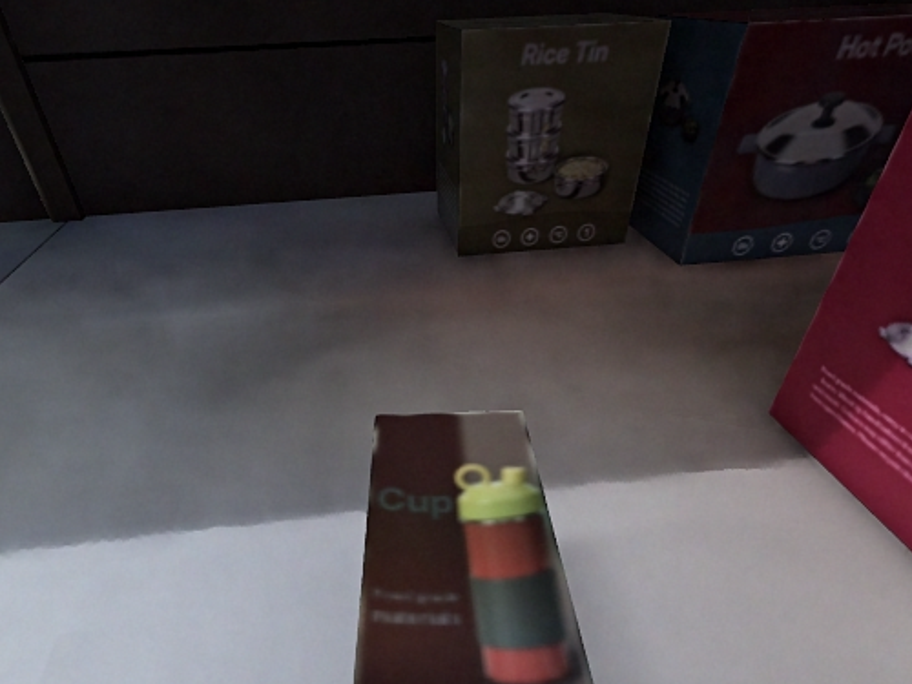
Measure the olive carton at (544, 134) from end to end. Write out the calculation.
True size ≈ 17.7 cm
Opposite edges: (435, 134), (647, 134)
Size in pixels = 647 − 435 = 212 px
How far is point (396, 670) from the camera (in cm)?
10.4
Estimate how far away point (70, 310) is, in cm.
41.5
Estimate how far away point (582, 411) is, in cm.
30.0
